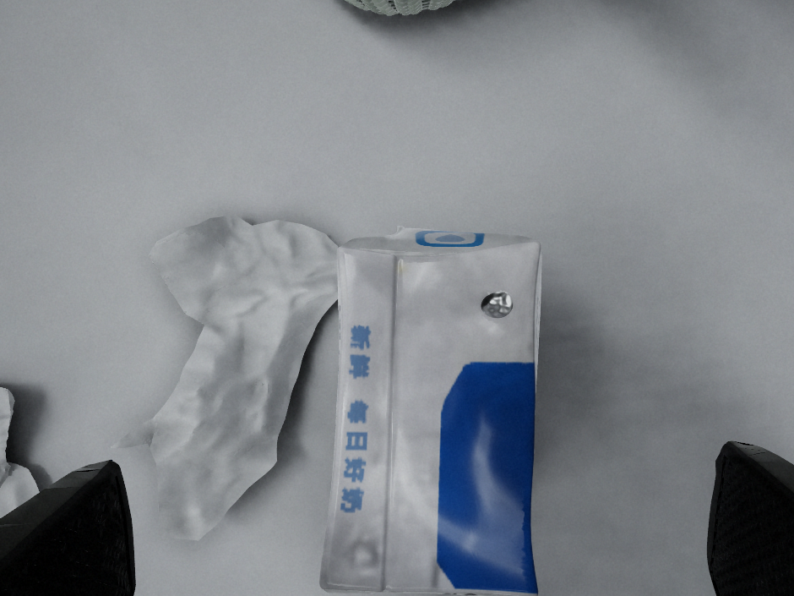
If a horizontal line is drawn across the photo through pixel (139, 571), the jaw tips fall above it.
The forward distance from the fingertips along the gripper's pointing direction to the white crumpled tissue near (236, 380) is 0.100 m.
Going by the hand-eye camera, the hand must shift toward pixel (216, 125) up.
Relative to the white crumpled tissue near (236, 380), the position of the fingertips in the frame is lower.
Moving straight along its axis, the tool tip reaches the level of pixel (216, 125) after 0.158 m.
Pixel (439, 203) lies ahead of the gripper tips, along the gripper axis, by 0.146 m.
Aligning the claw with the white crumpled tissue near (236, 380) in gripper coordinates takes 0.054 m left and 0.027 m down.
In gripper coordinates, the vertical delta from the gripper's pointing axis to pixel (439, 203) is 0.014 m up.
